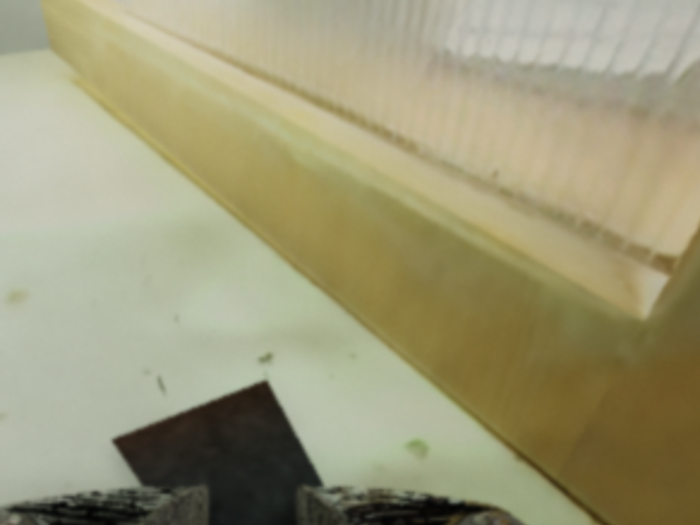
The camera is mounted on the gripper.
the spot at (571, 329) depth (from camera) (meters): 0.131
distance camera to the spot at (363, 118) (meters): 0.198
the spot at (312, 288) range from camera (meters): 0.207
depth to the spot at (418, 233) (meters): 0.162
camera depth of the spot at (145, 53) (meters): 0.290
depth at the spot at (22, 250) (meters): 0.210
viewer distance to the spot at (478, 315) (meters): 0.152
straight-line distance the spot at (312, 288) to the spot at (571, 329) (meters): 0.098
